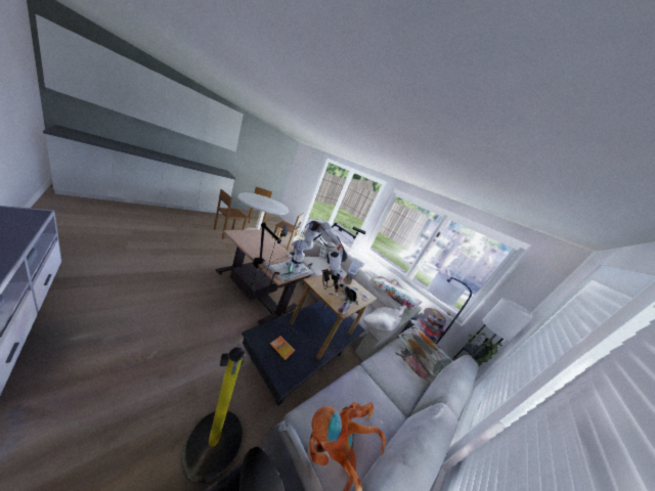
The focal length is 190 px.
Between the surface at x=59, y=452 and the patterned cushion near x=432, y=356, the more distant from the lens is the patterned cushion near x=432, y=356.
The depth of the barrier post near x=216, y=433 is 1183 mm.
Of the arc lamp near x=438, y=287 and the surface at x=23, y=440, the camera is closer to the surface at x=23, y=440.
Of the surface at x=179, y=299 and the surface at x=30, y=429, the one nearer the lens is the surface at x=30, y=429.
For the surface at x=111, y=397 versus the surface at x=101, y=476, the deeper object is the surface at x=111, y=397.
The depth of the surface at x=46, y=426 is 1127 mm.
